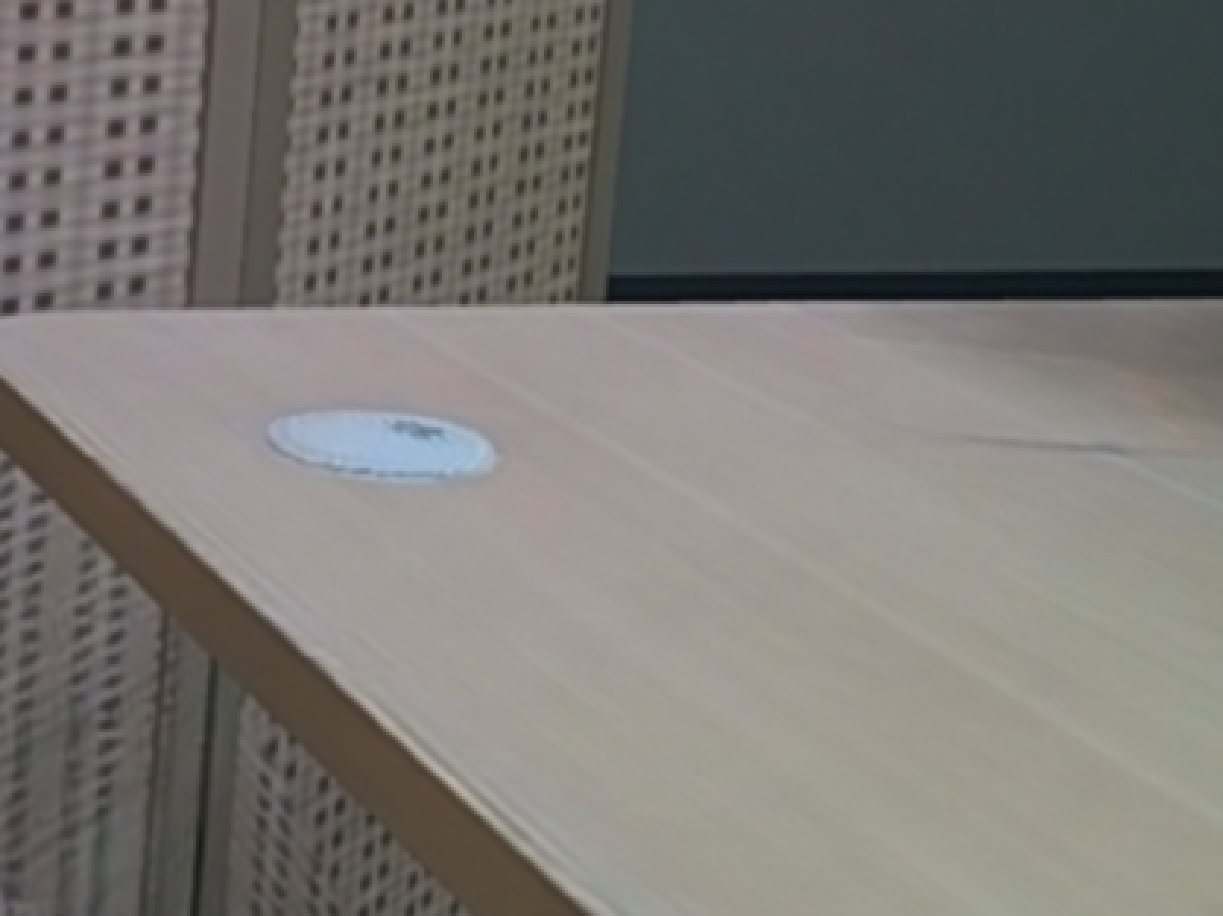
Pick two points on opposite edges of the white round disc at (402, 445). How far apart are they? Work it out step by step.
Physical size ≈ 7.3 cm
Edge pixels: (266, 436), (494, 452)
Size in pixels = √((494 − 266)² + (452 − 436)²) = 229 px
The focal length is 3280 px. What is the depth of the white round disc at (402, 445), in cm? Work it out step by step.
Depth = focal length × physical size / size in pixels = 3280 × 7.3 / 229 = 104.6 cm
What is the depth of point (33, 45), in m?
1.45
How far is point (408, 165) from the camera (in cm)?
174.6
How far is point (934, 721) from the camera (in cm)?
83.9
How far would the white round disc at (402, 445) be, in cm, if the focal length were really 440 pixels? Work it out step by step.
Depth = focal length × physical size / size in pixels = 440 × 7.3 / 229 = 14.0 cm
